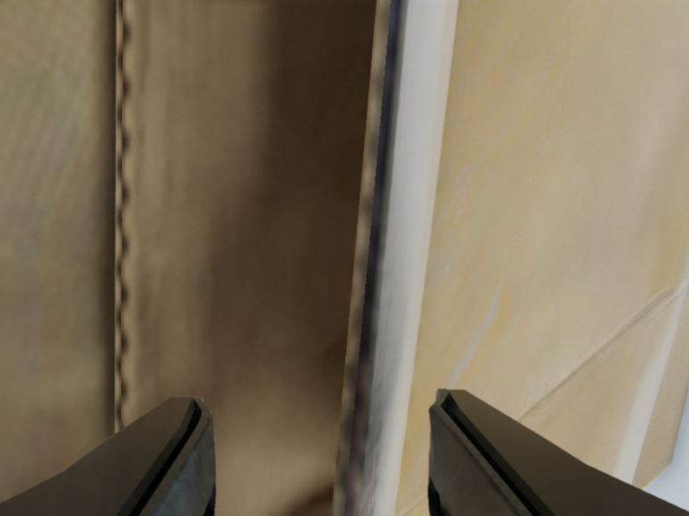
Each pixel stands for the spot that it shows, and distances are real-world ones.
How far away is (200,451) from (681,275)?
0.339 meters

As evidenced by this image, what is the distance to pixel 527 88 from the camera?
0.195 meters

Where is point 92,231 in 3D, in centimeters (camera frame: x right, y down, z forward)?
(-3.4, -0.4, 12.6)

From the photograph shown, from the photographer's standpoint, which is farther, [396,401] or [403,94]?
[396,401]

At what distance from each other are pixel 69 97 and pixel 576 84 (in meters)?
0.138

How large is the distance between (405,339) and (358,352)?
27 millimetres

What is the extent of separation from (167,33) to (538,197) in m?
0.117

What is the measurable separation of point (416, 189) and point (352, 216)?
0.148 feet

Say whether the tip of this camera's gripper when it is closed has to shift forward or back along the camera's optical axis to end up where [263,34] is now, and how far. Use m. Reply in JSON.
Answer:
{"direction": "forward", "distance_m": 0.019}

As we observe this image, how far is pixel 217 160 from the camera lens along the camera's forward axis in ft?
0.438

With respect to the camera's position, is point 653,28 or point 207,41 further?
point 653,28

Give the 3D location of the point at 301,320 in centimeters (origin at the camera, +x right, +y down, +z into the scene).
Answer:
(-0.7, 1.1, 16.0)

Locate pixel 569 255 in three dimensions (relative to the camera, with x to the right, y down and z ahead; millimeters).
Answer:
(58, -1, 247)

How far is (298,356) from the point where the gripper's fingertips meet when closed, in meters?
0.043

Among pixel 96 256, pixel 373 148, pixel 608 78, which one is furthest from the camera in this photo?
pixel 608 78

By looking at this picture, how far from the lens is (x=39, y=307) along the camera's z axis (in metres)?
0.120

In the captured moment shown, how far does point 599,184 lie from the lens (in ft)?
0.848

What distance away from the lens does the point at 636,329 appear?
13.45 inches

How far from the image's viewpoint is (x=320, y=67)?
151mm

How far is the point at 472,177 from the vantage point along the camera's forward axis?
0.588 ft

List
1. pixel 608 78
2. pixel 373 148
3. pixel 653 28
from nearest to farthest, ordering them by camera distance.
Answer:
pixel 373 148 < pixel 608 78 < pixel 653 28

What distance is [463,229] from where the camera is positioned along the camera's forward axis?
0.594 ft

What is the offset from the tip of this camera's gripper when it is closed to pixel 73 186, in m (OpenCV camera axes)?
(-0.033, -0.034, 0.003)

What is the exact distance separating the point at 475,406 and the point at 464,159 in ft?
0.250

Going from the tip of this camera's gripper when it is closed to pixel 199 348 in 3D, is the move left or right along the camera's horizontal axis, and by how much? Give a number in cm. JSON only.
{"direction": "left", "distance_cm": 1.9}

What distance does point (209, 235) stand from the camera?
0.135 m
